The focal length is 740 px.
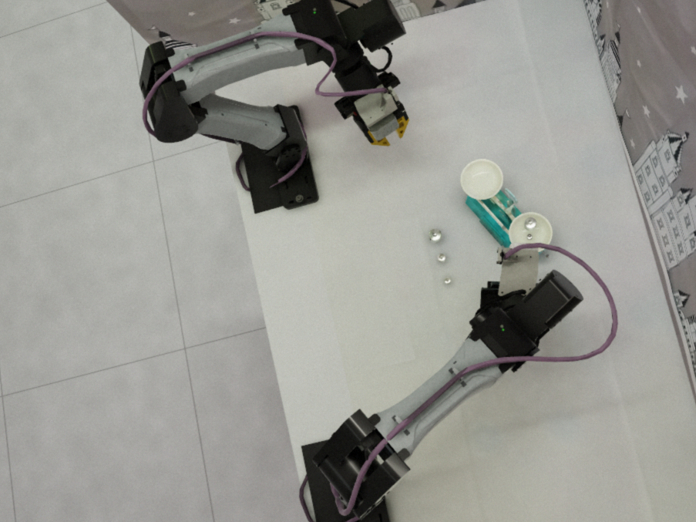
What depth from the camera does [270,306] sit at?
138.0cm

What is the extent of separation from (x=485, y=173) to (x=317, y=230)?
0.335 meters

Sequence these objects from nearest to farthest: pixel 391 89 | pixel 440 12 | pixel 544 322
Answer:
1. pixel 544 322
2. pixel 391 89
3. pixel 440 12

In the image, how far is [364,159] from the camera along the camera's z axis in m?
1.397

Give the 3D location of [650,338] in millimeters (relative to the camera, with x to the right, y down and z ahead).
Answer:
(506, 130, 1231)

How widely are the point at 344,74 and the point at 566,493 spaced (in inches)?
29.95

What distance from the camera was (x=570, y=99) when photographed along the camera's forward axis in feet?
4.386

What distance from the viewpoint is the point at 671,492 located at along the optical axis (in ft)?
3.872

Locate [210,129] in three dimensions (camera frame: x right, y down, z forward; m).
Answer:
(-0.216, -0.205, 1.163)

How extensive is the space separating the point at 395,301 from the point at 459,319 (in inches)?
4.73

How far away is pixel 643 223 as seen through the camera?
4.163 feet

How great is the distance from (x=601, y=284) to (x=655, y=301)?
1.151 feet

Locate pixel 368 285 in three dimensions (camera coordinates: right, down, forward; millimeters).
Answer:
(36, 45, 1349)

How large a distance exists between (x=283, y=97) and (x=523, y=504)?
0.866 m

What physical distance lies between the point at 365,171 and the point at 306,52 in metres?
0.389

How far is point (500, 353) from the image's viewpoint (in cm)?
92.5

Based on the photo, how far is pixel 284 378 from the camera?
1.348 metres

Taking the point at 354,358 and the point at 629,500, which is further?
the point at 354,358

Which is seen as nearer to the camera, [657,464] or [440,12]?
[657,464]

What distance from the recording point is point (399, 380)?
1304mm

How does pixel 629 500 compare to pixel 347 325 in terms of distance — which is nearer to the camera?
pixel 629 500

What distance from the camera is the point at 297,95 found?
145.2 centimetres

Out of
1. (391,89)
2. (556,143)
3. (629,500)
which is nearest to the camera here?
(391,89)
